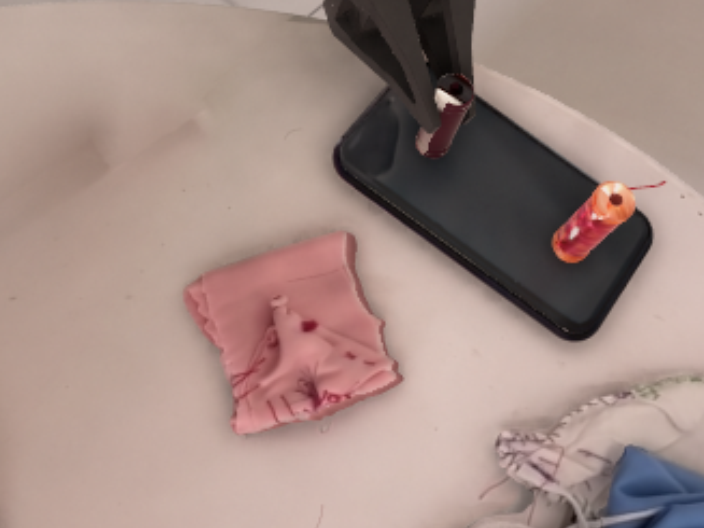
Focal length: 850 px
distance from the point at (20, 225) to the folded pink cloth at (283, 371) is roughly 14.2 cm
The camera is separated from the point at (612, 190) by 36.2 cm.
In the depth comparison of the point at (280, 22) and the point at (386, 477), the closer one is the point at (386, 477).
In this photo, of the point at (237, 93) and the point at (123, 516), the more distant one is the point at (237, 93).
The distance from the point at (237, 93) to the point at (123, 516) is 20.9 cm.
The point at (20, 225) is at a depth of 40.6 cm.
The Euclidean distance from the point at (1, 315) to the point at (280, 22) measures 20.2 cm.
